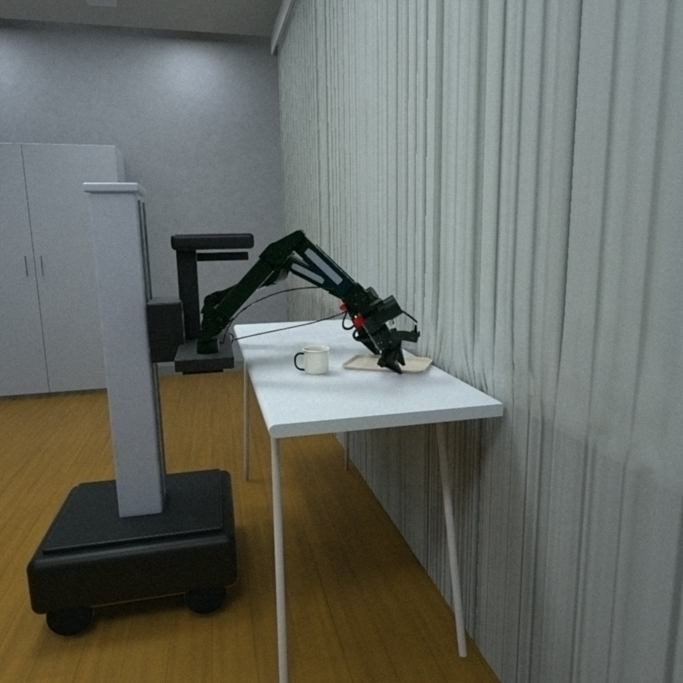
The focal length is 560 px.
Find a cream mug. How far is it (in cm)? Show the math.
Location: (313, 367)
Edge pixels: (294, 360), (328, 360)
Size in the image = 328 - 294 = 34 px
Actual size ≈ 10.0 cm
Distance = focal length * actual size / size in the image = 560 * 10.0 / 34 = 164.7 cm
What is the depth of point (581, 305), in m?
1.023
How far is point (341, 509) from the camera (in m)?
2.346
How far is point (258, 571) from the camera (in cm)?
191.6
